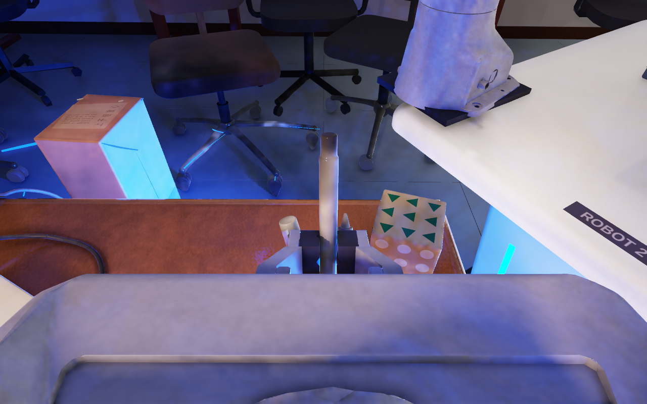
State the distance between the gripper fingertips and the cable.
328 mm

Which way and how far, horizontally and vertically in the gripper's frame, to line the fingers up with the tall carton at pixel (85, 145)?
left: 292 mm, then down: 34 mm

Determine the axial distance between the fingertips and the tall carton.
267 mm

